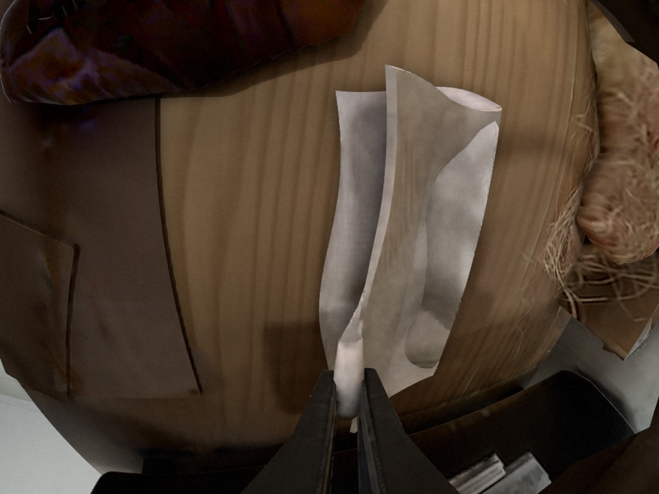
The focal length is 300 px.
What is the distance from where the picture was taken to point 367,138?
0.087 m

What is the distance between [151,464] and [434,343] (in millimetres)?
198

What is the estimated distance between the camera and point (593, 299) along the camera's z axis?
14.8cm

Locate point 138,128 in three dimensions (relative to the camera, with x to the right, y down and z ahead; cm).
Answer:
(-5.5, -3.4, 6.9)

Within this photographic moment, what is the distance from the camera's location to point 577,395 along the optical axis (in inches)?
6.88

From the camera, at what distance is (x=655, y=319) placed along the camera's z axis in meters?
0.142

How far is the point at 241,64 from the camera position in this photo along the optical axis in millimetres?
60

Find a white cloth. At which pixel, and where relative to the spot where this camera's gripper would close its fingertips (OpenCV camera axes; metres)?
(394, 240), offset (0.014, -0.047, -0.006)

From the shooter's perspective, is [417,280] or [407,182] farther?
[417,280]

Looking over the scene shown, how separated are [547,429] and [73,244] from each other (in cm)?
29.6

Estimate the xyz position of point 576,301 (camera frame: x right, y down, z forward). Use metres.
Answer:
(0.177, 0.039, 0.162)

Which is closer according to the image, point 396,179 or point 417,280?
point 396,179

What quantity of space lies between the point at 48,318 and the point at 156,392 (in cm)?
6.1

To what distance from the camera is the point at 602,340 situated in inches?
5.40

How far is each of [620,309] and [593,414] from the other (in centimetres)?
10.9

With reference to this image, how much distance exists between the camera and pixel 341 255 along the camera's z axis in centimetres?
10.2

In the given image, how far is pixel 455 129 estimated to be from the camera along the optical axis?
0.286ft
